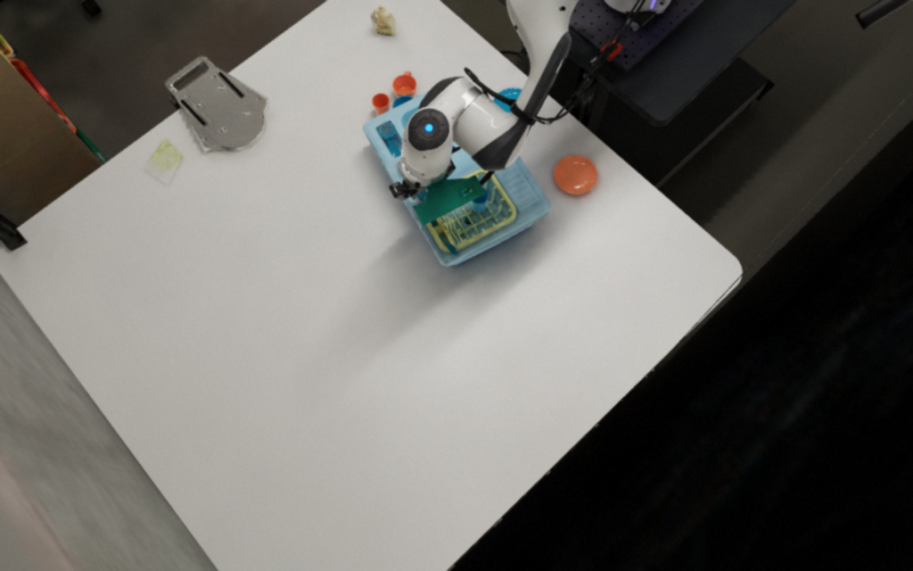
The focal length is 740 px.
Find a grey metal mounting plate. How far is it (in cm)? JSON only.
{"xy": [231, 125], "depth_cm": 173.7}
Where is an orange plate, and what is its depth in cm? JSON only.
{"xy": [578, 181], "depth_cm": 168.5}
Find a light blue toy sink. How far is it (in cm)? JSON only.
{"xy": [517, 172], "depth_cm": 158.6}
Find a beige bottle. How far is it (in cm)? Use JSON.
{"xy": [386, 18], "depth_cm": 177.9}
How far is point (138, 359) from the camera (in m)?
1.572
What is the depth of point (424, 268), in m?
1.627
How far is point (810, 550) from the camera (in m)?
0.449
